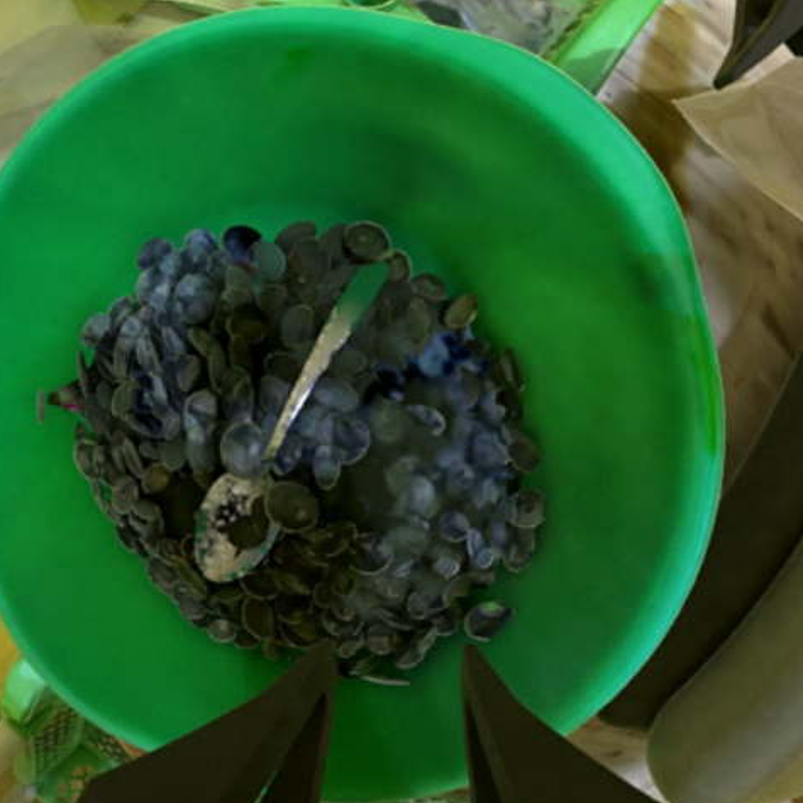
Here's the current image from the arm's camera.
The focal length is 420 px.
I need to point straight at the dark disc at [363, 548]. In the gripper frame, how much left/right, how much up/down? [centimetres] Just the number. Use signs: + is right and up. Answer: (-2.2, -2.4)
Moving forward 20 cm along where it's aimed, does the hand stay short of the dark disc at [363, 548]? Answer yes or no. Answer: no
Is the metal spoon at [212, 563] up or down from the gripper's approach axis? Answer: down
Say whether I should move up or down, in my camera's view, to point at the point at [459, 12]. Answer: up
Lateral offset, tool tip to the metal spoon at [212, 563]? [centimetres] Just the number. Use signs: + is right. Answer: -9.3
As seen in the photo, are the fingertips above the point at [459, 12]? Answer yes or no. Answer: no
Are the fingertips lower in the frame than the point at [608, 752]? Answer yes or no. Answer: no
